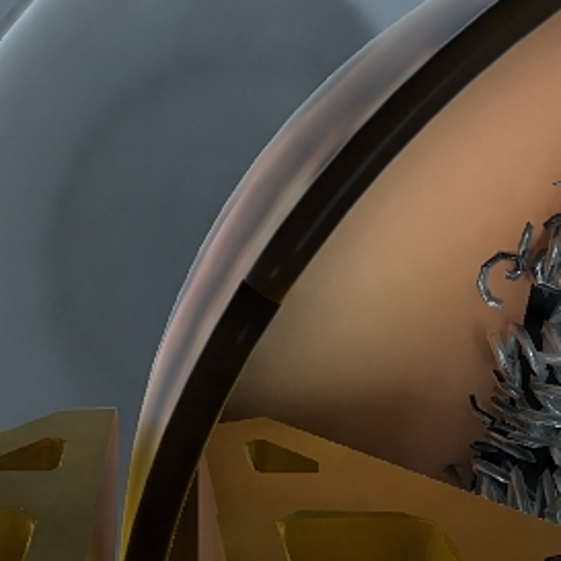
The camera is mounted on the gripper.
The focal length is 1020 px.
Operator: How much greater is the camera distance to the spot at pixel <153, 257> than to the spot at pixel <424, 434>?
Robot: Taking the spot at pixel <424, 434> as the reference, the spot at pixel <153, 257> is farther away by 78 millimetres.
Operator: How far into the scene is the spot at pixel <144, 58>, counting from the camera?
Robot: From where the picture was taken, the spot at pixel <144, 58> is about 160 millimetres away.
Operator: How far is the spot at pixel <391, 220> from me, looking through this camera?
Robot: Measured from the camera, the spot at pixel <391, 220> is 87 millimetres away.
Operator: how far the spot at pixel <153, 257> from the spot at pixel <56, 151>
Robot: In the real scene, the spot at pixel <153, 257> and the spot at pixel <56, 151> are separated by 29 millimetres, point to point.
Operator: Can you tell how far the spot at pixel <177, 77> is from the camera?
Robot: The distance from the camera to the spot at pixel <177, 77> is 167 millimetres.
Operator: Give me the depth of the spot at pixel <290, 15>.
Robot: The distance between the lens and the spot at pixel <290, 15> is 168 millimetres.
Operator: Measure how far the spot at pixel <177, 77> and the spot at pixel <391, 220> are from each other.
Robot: From the spot at pixel <177, 77> to the spot at pixel <391, 220> it is 89 millimetres.
